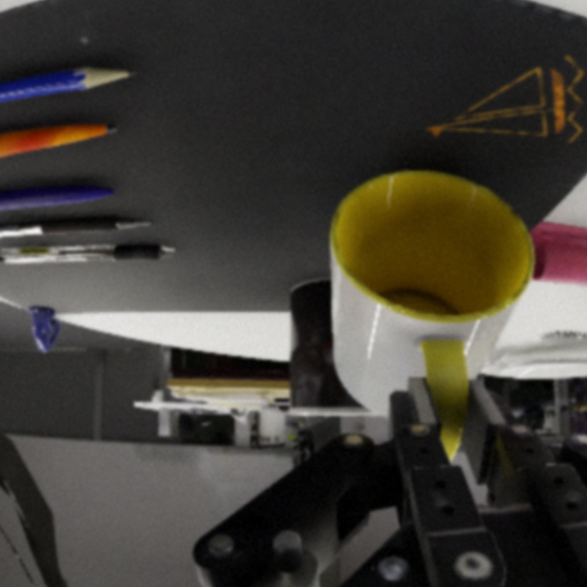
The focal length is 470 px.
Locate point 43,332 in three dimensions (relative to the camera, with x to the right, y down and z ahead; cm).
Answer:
(-26.7, 3.2, 45.2)

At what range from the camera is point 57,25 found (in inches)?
4.77

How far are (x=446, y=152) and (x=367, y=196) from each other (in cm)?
3.9

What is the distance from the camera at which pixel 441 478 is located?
90 mm

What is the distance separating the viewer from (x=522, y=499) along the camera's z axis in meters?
0.090

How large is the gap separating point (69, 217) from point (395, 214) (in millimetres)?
184

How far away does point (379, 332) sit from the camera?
0.566 ft

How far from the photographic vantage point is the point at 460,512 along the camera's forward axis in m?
0.078

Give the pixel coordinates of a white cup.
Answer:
(399, 282)

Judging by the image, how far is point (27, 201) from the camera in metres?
0.212

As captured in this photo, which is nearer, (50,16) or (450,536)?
(450,536)

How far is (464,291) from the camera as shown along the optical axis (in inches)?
9.42

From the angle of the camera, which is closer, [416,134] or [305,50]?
[305,50]

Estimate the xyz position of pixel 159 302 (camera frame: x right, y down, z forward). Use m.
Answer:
(-0.127, 0.006, 0.433)

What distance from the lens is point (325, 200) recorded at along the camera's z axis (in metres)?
0.238

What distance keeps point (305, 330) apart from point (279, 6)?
25.6cm

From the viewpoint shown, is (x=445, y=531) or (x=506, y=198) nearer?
(x=445, y=531)
